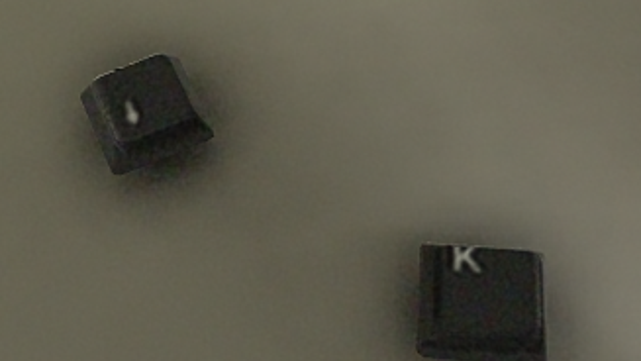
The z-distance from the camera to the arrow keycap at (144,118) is 0.149 meters.
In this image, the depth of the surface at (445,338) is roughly 0.134 meters.
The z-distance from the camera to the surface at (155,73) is 0.153 meters.
